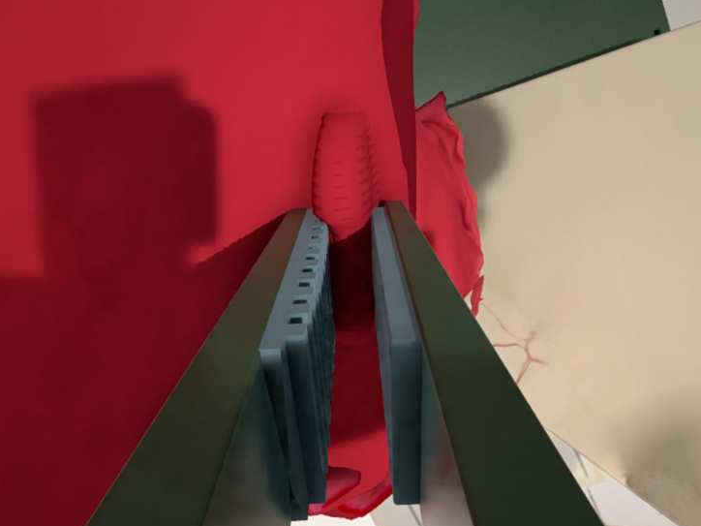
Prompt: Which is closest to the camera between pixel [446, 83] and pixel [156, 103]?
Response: pixel [156, 103]

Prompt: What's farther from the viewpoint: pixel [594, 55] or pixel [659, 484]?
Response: pixel [594, 55]

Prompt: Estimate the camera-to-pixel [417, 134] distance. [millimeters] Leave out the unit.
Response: 114

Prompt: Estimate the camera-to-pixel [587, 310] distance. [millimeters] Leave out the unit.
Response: 487

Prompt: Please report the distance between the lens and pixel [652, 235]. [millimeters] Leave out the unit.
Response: 475

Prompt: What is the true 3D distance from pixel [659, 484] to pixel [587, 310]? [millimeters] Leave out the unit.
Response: 244

